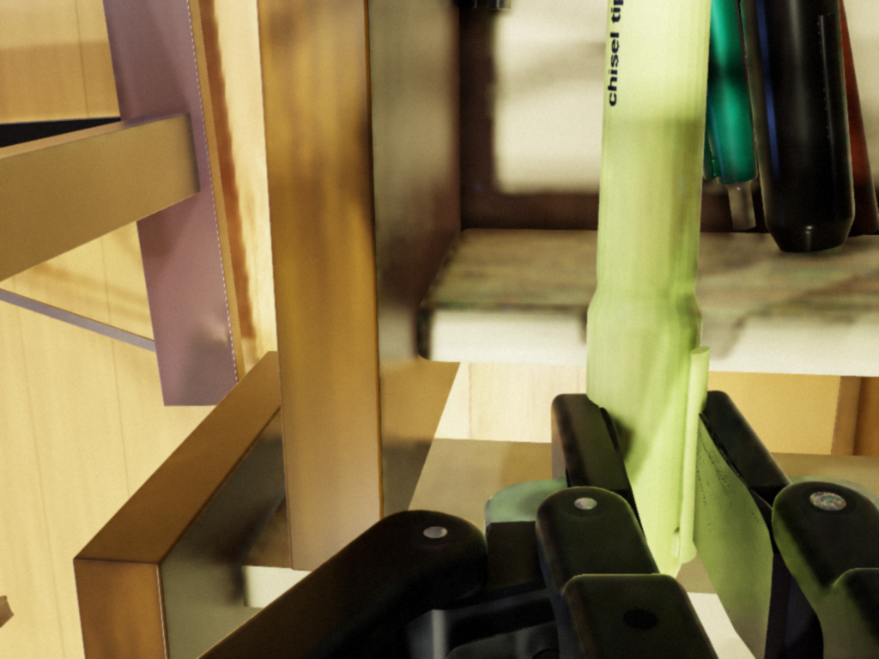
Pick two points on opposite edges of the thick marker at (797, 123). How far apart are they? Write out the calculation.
Real span ≈ 1.9 cm
Endpoints: (754, 127), (847, 120)
Span in pixels = sqrt((847 - 754)^2 + (127 - 120)^2) = 93 px
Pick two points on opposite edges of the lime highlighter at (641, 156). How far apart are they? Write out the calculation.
Real span ≈ 1.4 cm
Endpoints: (601, 155), (702, 159)
Span in pixels = sqrt((702 - 601)^2 + (159 - 155)^2) = 101 px
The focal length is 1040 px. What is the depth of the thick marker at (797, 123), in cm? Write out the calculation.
Depth = focal length * real span / span in pixels = 1040 * 1.9 / 93 = 21.2 cm
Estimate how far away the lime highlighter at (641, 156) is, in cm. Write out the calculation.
Depth = focal length * real span / span in pixels = 1040 * 1.4 / 101 = 14.4 cm
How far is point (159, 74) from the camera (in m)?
1.145
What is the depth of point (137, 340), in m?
1.295
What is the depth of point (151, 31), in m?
1.132
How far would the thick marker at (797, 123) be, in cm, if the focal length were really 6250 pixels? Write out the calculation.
Depth = focal length * real span / span in pixels = 6250 * 1.9 / 93 = 127.7 cm
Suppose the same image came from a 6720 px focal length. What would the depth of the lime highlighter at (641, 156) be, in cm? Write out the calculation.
Depth = focal length * real span / span in pixels = 6720 * 1.4 / 101 = 93.1 cm
